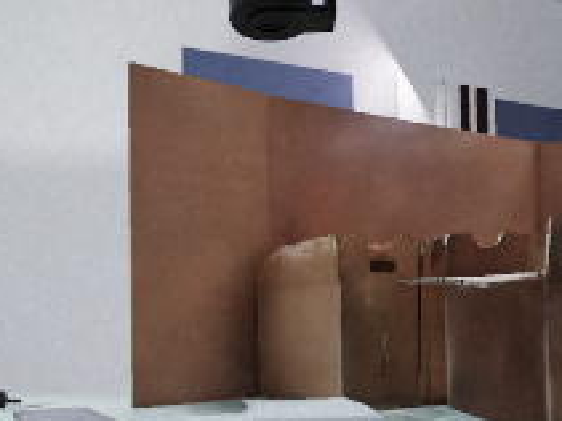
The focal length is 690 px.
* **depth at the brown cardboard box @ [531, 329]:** 23.1 in
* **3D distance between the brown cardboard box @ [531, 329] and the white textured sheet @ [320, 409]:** 7.8 in
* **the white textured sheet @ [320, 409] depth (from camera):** 21.4 in
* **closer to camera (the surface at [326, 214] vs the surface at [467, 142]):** The surface at [326, 214]
